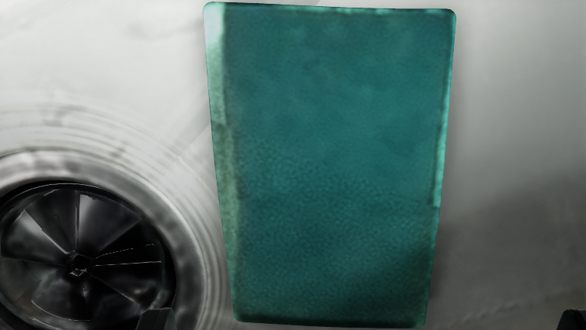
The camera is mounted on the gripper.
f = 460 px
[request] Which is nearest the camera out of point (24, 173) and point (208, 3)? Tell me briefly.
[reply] Point (208, 3), I think.
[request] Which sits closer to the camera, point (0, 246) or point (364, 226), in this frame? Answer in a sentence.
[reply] I'd say point (364, 226).
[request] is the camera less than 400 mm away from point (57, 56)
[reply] yep
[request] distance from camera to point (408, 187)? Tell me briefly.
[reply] Maybe 154 mm.
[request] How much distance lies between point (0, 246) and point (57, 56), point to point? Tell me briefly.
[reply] Estimated: 97 mm.
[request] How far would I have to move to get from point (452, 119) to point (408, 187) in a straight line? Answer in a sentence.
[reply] My estimate is 32 mm.
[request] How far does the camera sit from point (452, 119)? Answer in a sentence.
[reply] Its depth is about 165 mm.
